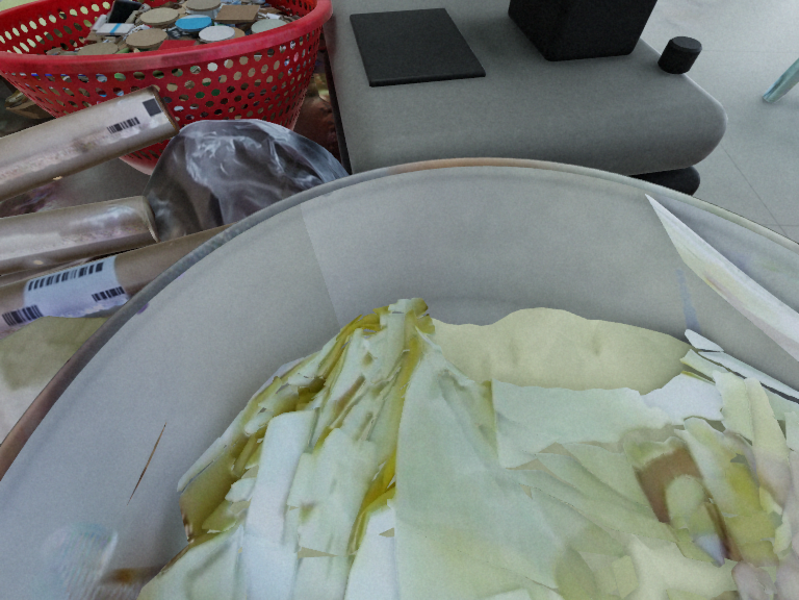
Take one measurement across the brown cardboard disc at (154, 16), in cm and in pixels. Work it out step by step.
Actual span ≈ 6.2 cm
Edges: (140, 19), (179, 13)
Span in pixels = √((179 − 140)² + (19 − 13)²) = 39 px
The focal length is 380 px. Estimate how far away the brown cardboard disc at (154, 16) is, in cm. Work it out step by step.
Distance from the camera = focal length × actual span ÷ span in pixels = 380 × 6.2 ÷ 39 = 60.4 cm
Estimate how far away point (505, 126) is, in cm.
42.2
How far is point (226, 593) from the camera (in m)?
0.25
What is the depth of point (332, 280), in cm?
38.4
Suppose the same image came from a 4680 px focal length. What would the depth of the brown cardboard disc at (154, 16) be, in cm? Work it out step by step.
Distance from the camera = focal length × actual span ÷ span in pixels = 4680 × 6.2 ÷ 39 = 744.0 cm
